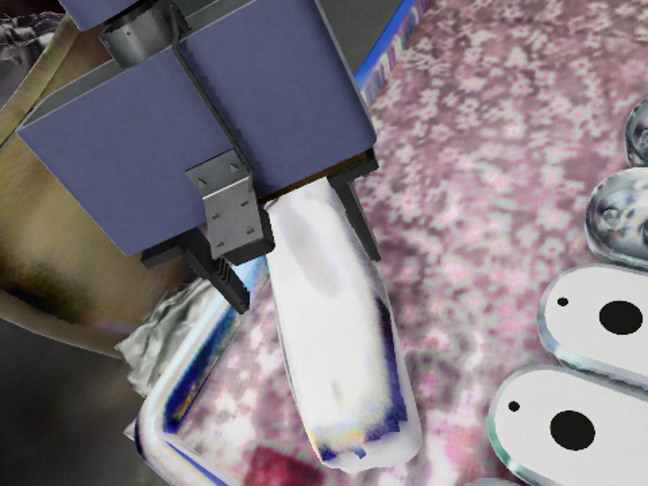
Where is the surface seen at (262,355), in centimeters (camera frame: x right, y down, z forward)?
(-4.8, 8.7, 42.8)

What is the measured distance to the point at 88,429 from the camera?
3.923ft

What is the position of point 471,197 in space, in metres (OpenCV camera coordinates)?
(0.111, -0.034, 0.423)

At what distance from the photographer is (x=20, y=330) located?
1434 millimetres

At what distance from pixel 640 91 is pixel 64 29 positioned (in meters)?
0.697

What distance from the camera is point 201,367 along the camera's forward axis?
16.93 inches

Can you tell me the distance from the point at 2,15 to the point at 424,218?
1.025 metres

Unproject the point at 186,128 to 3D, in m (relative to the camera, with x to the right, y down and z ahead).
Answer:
(-0.063, -0.052, 0.251)

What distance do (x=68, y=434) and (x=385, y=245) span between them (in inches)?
42.53

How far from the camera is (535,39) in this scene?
0.468 meters

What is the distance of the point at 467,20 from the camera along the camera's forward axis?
0.505 metres

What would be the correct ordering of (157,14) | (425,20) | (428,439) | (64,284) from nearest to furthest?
(157,14) < (428,439) < (425,20) < (64,284)

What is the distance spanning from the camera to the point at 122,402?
3.920 ft

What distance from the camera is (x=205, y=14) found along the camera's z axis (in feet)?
0.812

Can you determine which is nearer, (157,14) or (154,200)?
(157,14)

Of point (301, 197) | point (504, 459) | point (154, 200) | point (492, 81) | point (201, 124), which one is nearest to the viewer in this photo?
point (201, 124)

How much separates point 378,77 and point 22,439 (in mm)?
1220

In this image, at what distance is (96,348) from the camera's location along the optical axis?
108.9 cm

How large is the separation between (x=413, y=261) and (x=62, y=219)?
0.606 metres

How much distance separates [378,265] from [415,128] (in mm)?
128

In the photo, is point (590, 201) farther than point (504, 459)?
Yes

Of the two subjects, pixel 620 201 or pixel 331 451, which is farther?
pixel 620 201

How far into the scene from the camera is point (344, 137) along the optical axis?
25.8 centimetres
